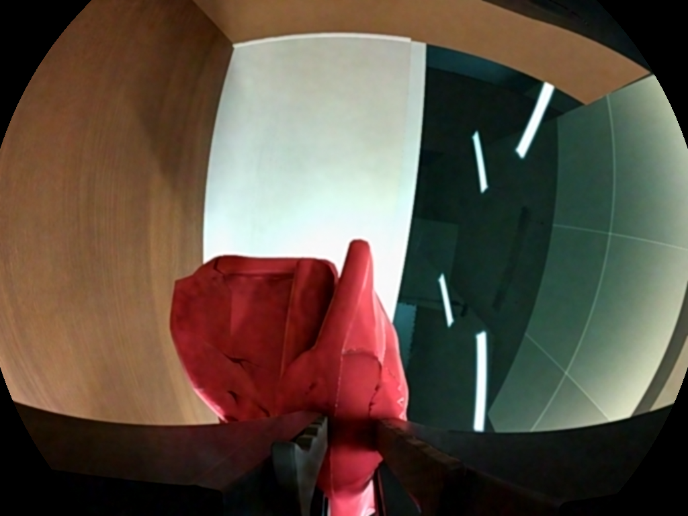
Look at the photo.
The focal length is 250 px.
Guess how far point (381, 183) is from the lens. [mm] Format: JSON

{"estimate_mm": 387}

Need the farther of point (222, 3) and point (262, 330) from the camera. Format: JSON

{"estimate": "point (222, 3)"}

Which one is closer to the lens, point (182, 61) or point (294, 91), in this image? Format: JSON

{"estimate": "point (182, 61)"}

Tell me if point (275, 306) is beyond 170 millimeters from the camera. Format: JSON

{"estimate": false}

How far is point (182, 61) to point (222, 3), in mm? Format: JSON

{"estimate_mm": 126}

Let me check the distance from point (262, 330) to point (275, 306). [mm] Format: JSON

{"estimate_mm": 14}

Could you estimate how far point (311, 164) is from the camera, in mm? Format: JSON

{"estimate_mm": 395}

